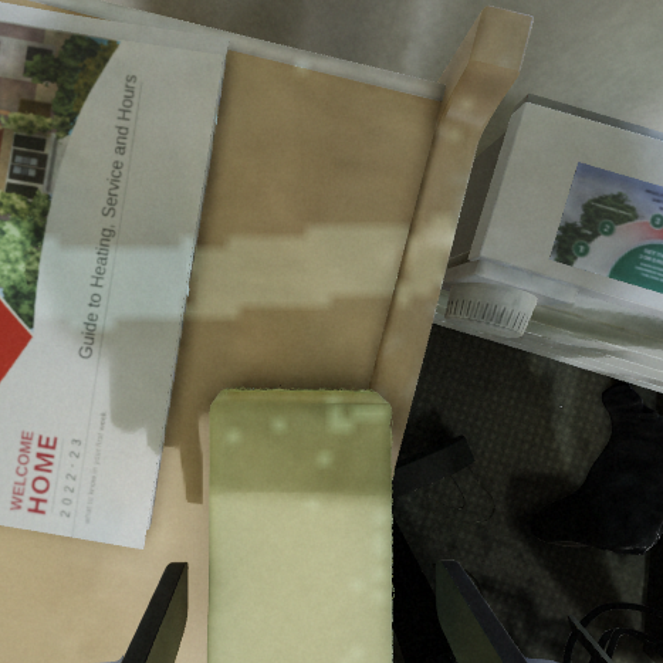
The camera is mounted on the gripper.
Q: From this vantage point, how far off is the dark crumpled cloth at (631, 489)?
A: 946 millimeters.
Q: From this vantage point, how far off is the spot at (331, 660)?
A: 109 millimeters.
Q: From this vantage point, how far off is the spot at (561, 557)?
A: 1000 millimeters.
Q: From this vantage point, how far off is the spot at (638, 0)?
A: 171 millimeters.
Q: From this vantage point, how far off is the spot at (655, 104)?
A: 230 millimeters.
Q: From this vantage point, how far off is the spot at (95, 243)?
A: 103 millimeters.
